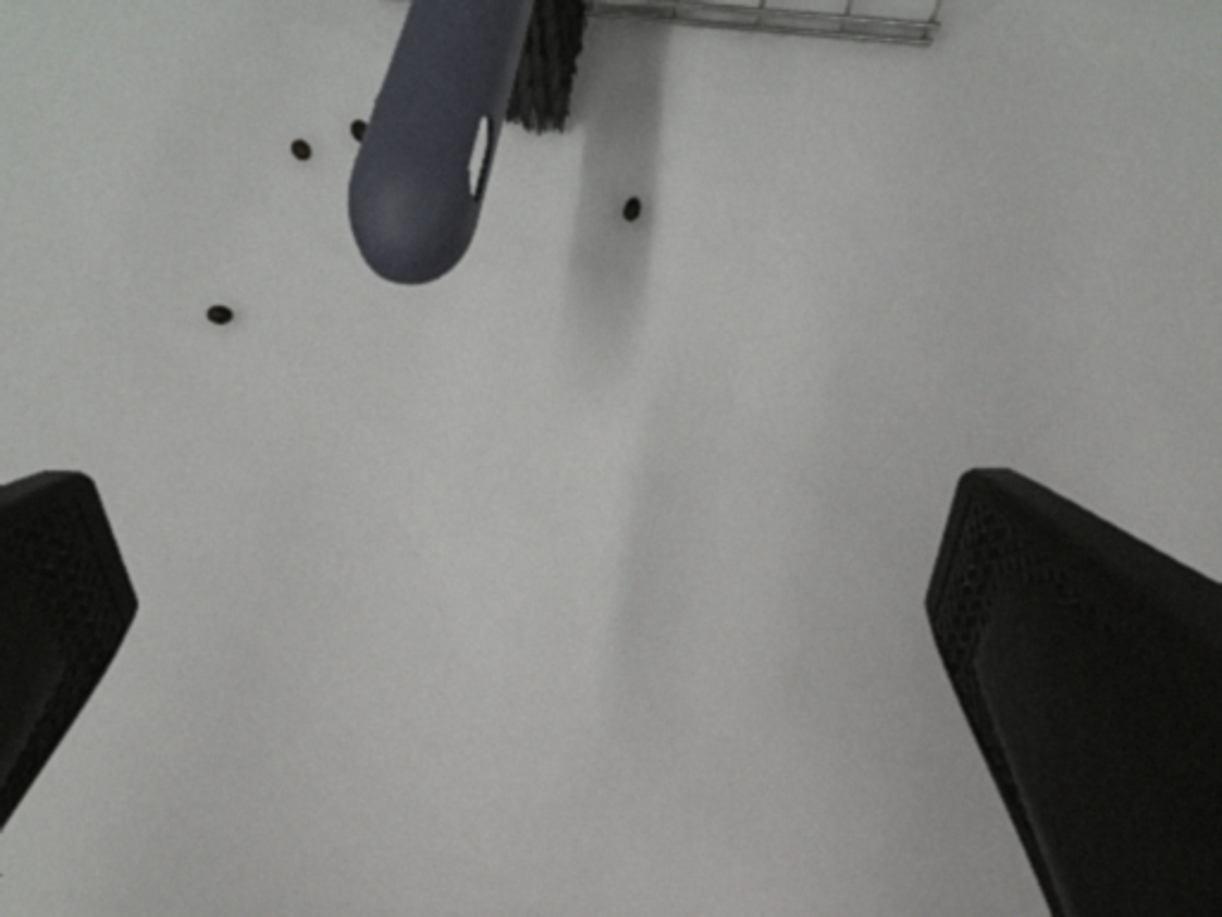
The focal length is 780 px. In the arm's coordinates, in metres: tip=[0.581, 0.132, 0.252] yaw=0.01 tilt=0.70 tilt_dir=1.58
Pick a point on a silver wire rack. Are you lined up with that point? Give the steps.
Silver wire rack: pixel (650, 17)
Spot straight below the gripper: (585, 578)
Gap right in the picture: about 0.027 m
Gap up in the picture: about 0.247 m
Picture right, in the arm's axes = (cos(yaw), sin(yaw)) = (cos(0.01), sin(0.01)) = (1.000, 0.010)
Picture up, in the arm's axes = (-sin(yaw), cos(yaw)) = (-0.010, 1.000)
Move = gap right * picture right + gap up * picture up = 0.027 * (1.000, 0.010) + 0.247 * (-0.010, 1.000) = (0.025, 0.247) m
Target = tip + move = (0.581, 0.132) + (0.025, 0.247) = (0.606, 0.379) m
Distance to move = sqrt(0.025^2 + 0.247^2) = 0.248 m
Lined up (within 0.02 m)? 0.248 >= 0.02, so no
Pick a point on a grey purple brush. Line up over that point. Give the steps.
Grey purple brush: pixel (418, 139)
Spot straight below the gripper: (585, 578)
Gap right in the picture: about -0.033 m
Gap up in the picture: about 0.094 m
Picture right, in the arm's axes = (cos(yaw), sin(yaw)) = (cos(0.01), sin(0.01)) = (1.000, 0.010)
Picture up, in the arm's axes = (-sin(yaw), cos(yaw)) = (-0.010, 1.000)
Move = gap right * picture right + gap up * picture up = -0.033 * (1.000, 0.010) + 0.094 * (-0.010, 1.000) = (-0.034, 0.094) m
Target = tip + move = (0.581, 0.132) + (-0.034, 0.094) = (0.547, 0.226) m
Distance to move = sqrt((-0.034)^2 + 0.094^2) = 0.100 m
Lined up before moving (within 0.02 m)? 0.100 >= 0.02, so no
